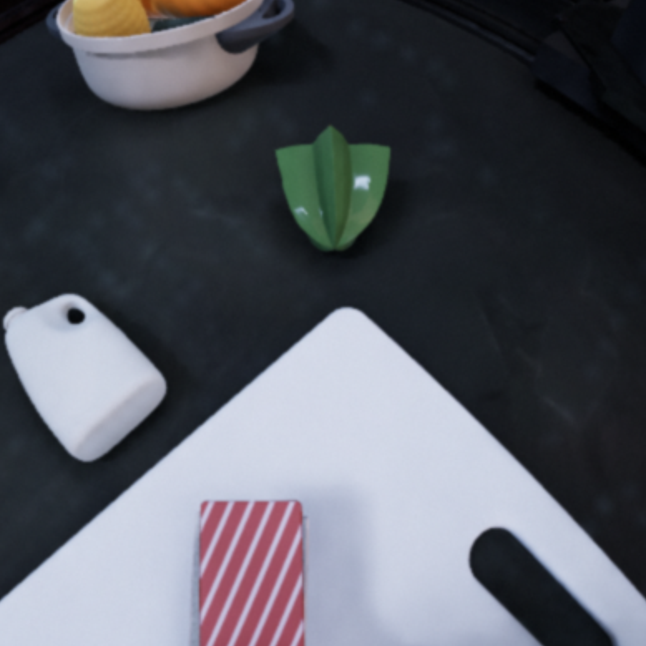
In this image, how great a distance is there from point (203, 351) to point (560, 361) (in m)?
0.147

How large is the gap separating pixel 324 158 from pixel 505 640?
188 millimetres

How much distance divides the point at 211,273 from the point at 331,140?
73 millimetres

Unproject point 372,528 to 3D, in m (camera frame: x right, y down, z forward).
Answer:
(0.017, 0.068, 0.154)

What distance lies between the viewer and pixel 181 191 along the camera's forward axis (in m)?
0.223

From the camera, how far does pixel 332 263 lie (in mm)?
209

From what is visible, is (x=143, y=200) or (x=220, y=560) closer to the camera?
(x=220, y=560)

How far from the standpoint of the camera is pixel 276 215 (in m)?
0.219

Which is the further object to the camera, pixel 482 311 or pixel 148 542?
pixel 482 311

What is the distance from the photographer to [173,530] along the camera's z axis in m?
0.149

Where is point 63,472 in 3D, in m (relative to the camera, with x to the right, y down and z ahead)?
(-0.095, 0.054, 0.159)

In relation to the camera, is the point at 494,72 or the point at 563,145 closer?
the point at 563,145

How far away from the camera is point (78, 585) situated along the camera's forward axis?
136 mm

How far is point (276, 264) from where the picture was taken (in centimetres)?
20.6

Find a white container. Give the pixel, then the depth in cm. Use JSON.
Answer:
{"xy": [97, 386], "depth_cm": 14.8}

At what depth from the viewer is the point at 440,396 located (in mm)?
178

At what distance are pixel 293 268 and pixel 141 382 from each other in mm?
82

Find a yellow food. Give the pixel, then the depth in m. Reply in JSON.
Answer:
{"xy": [98, 9], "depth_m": 0.188}

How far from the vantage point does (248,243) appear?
21.1 centimetres
